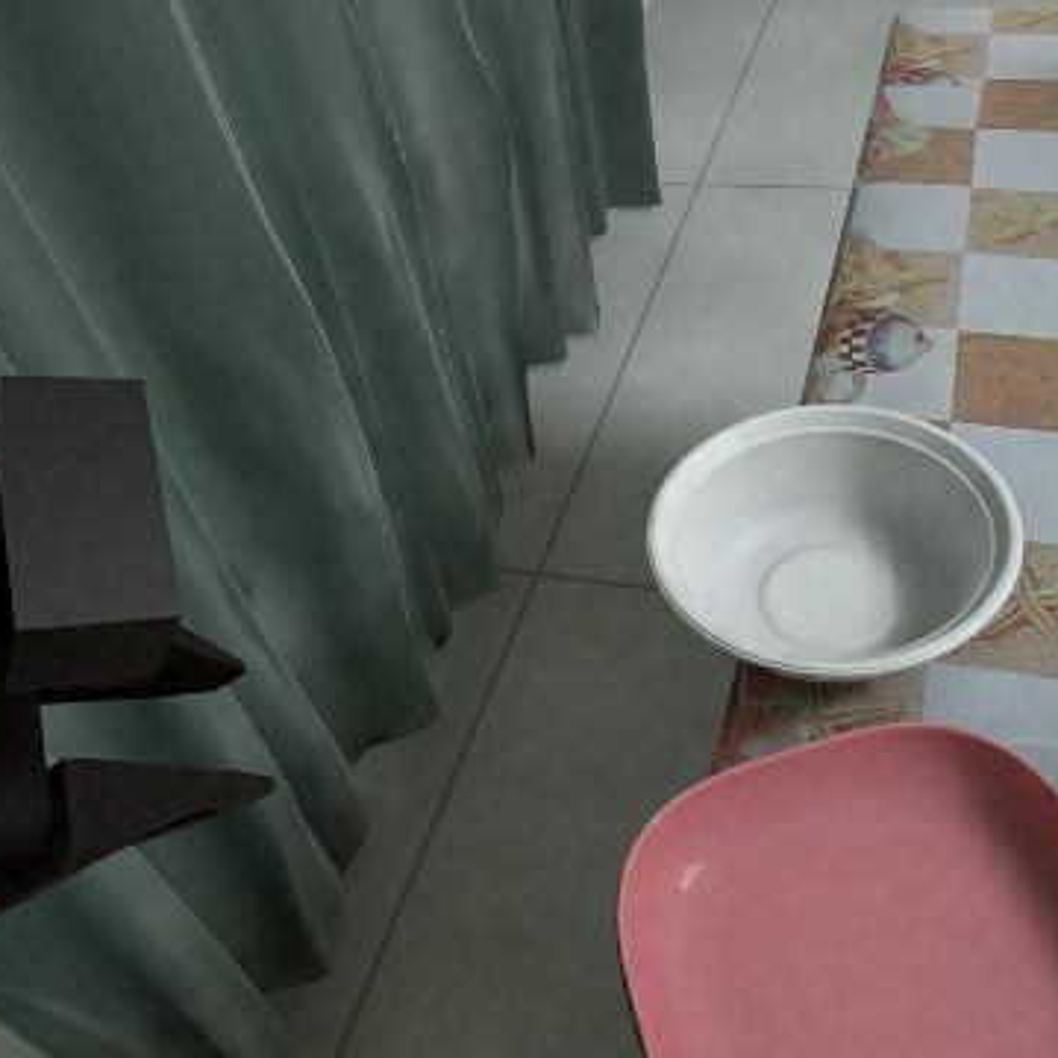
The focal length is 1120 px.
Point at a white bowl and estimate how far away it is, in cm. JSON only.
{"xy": [933, 556], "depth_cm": 44.9}
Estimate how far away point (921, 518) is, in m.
0.455
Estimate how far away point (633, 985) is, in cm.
31.7
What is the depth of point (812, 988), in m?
0.333
